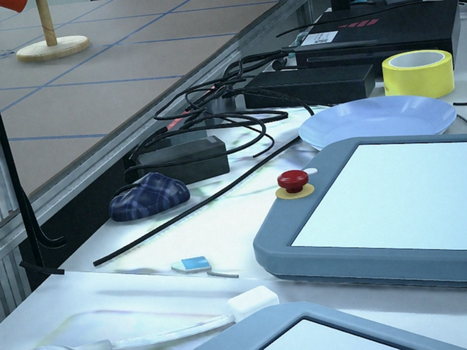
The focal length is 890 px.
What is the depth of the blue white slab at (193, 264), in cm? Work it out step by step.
True span: about 3.9 cm
Endpoints: (171, 268), (209, 262)
Span in pixels = sqrt((209 - 171)^2 + (268 - 262)^2) = 38 px
Depth = focal length * true span / span in pixels = 890 * 3.9 / 38 = 91.3 cm
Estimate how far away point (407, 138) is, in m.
1.007
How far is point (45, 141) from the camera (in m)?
1.106
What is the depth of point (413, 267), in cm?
74.6
